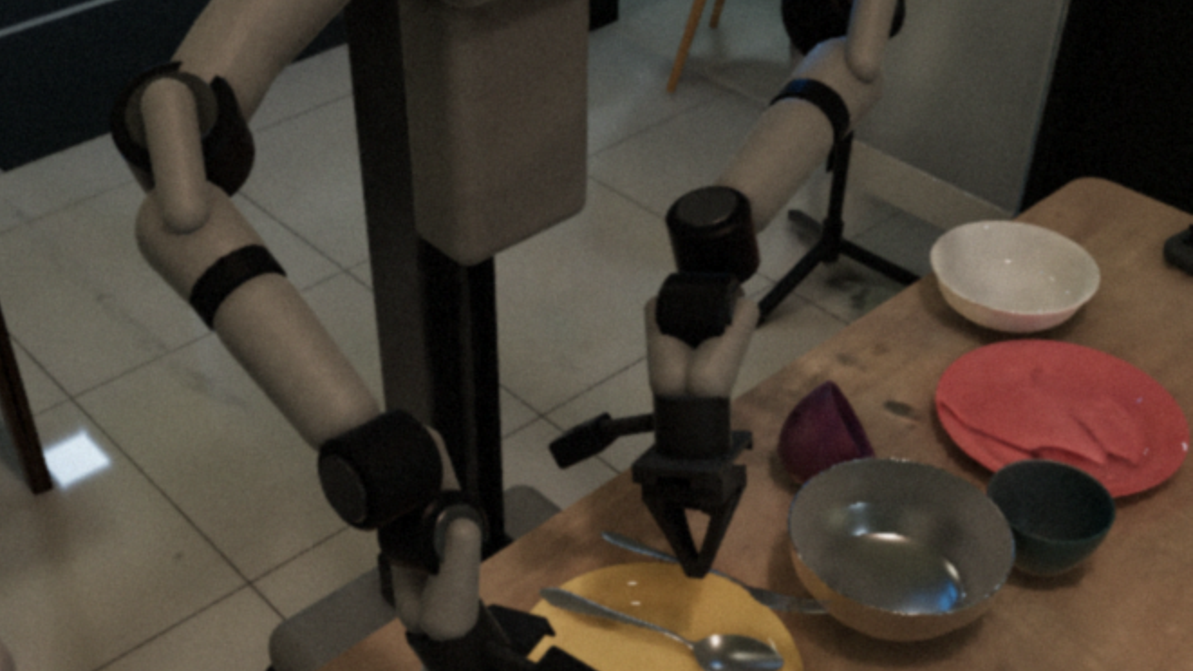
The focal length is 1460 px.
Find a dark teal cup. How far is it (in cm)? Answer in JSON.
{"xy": [1074, 529], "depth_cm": 122.1}
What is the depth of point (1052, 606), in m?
1.186
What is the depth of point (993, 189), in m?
2.846
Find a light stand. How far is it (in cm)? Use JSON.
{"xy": [830, 248], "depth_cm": 275.4}
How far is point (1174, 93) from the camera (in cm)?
251.9
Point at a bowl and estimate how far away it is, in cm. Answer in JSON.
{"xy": [935, 530], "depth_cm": 121.6}
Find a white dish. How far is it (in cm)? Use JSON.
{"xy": [1009, 274], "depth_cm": 152.5}
